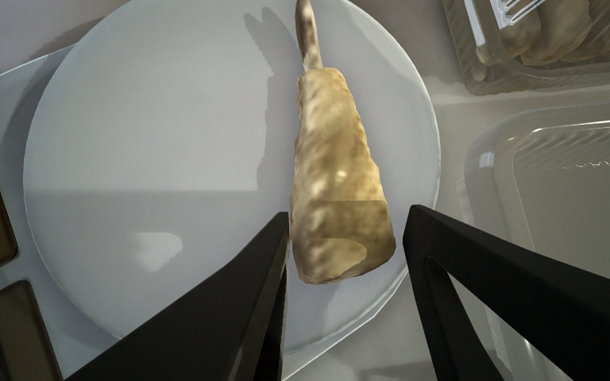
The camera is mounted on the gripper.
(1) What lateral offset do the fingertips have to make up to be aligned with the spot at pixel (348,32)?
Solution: Estimate: 0.005 meters right.
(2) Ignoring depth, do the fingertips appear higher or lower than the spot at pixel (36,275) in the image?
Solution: The fingertips are higher in the image.
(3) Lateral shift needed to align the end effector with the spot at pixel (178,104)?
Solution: For the spot at pixel (178,104): 0.059 meters left.
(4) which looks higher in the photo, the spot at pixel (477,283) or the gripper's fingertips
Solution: In the photo, the gripper's fingertips appear higher than the spot at pixel (477,283).
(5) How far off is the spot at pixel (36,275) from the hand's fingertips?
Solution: About 0.117 meters from the spot at pixel (36,275).
